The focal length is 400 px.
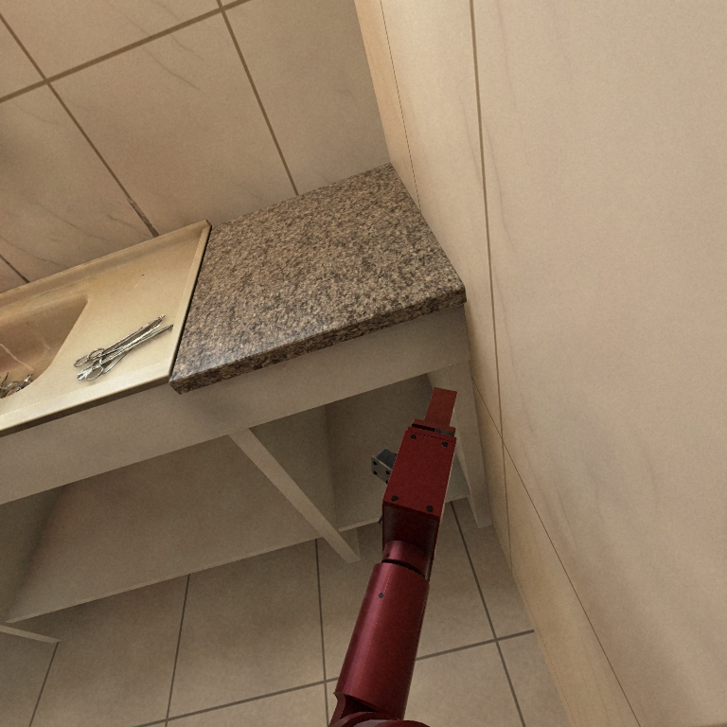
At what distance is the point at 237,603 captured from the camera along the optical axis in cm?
123.3

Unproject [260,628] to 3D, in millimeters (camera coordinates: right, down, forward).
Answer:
(-296, 763, 1167)

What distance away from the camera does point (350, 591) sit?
1.166m

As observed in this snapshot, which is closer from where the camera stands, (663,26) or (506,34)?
(663,26)

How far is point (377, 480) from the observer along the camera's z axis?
1137mm

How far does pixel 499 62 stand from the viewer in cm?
24.8

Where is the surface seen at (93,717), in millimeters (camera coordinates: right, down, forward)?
(-756, 990, 1132)

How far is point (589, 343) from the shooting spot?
246mm

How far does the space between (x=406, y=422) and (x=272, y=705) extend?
0.811 m

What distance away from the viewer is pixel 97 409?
2.033ft

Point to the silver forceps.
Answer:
[100,355]

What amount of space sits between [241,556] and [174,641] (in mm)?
401

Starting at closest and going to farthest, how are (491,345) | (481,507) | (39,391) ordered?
(491,345) → (39,391) → (481,507)

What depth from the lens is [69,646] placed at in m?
1.289

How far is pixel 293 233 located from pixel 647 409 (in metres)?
0.713

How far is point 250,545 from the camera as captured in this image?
1110 mm

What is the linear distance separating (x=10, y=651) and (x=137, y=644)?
19.36 inches

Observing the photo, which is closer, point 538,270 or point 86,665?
point 538,270
